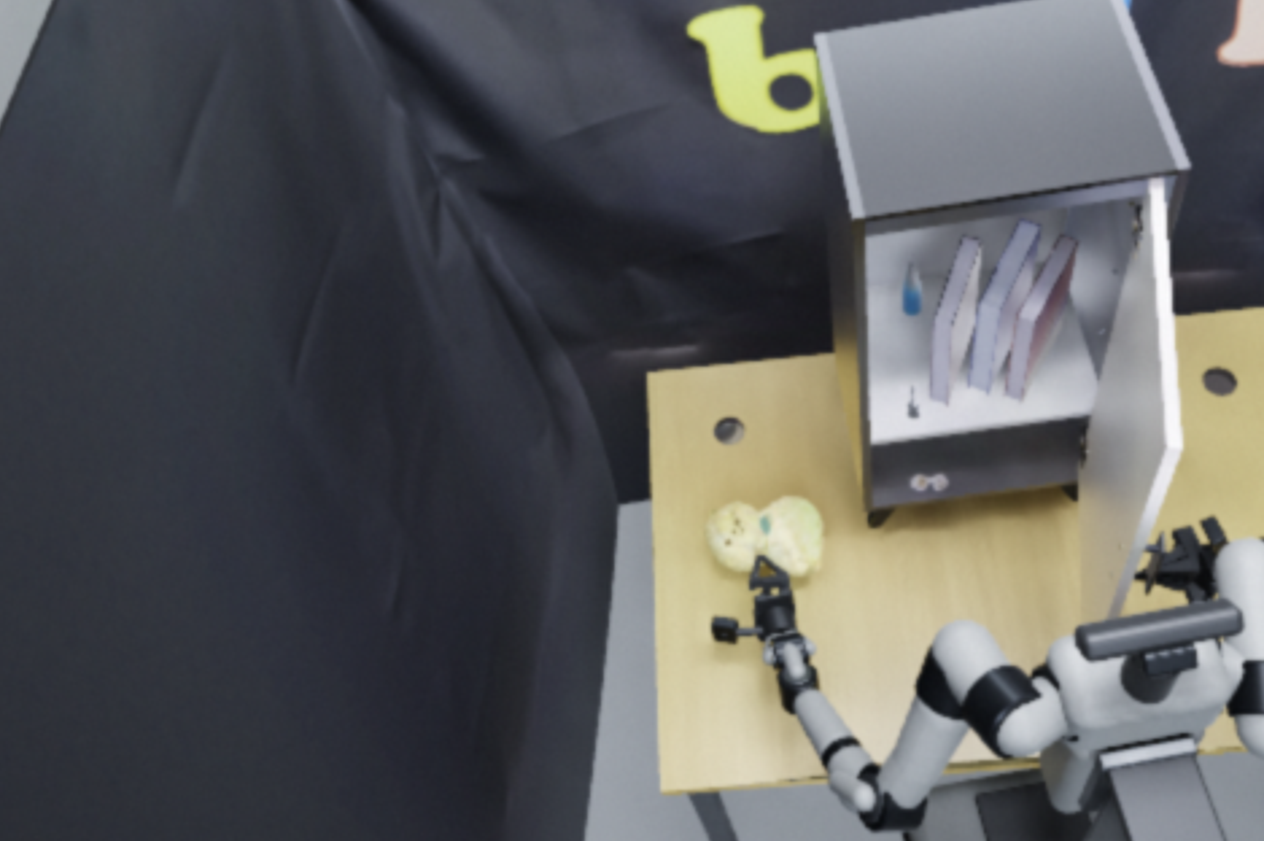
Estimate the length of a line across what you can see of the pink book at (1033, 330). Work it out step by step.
True size ≈ 25.8 cm
Opposite edges: (1005, 388), (1077, 242)
Apparent size = √((1077 - 1005)² + (388 - 242)²) = 163 px
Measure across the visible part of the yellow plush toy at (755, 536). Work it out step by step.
True size ≈ 20.4 cm
Opposite edges: (704, 536), (822, 536)
Apparent size = 822 - 704 = 118 px
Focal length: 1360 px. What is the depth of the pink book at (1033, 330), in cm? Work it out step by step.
Depth = focal length × true size / apparent size = 1360 × 25.8 / 163 = 215.3 cm
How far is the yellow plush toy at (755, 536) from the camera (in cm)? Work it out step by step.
Depth = focal length × true size / apparent size = 1360 × 20.4 / 118 = 235.1 cm
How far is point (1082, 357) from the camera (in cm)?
216.1
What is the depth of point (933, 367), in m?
2.074
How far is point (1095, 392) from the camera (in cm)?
212.3
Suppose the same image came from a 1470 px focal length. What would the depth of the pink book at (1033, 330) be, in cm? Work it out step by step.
Depth = focal length × true size / apparent size = 1470 × 25.8 / 163 = 232.7 cm
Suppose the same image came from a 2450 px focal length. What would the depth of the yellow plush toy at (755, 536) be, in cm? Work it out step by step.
Depth = focal length × true size / apparent size = 2450 × 20.4 / 118 = 423.6 cm
